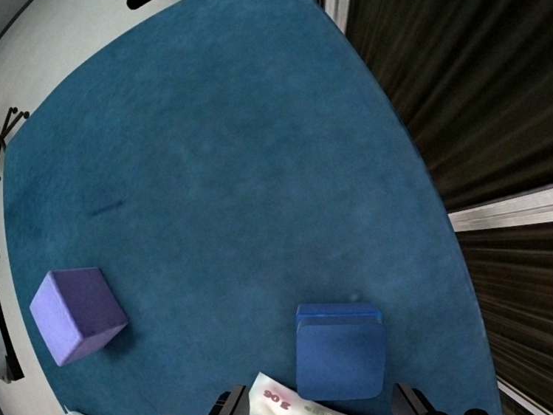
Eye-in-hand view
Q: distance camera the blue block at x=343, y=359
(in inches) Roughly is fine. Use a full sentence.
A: The photo places the blue block at x=343, y=359 at a depth of 6 in.
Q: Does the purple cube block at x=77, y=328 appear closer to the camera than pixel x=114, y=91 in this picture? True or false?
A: true
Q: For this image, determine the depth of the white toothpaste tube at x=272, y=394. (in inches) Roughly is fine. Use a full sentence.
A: The distance from the camera to the white toothpaste tube at x=272, y=394 is 8 in.
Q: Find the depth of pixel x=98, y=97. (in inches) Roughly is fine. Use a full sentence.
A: From where the picture was taken, pixel x=98, y=97 is about 11 in away.
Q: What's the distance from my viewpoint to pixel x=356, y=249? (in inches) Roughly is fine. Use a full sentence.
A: As far as I can tell, pixel x=356, y=249 is 8 in from the camera.
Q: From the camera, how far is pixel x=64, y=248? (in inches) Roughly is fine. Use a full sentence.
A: Pixel x=64, y=248 is at a depth of 10 in.
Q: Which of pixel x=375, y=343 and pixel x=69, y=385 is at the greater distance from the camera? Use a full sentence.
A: Between pixel x=375, y=343 and pixel x=69, y=385, the one lying at greater depth is pixel x=69, y=385.
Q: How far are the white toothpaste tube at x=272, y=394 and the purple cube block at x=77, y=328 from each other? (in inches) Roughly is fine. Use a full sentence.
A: The Euclidean distance from the white toothpaste tube at x=272, y=394 to the purple cube block at x=77, y=328 measures 7 in.
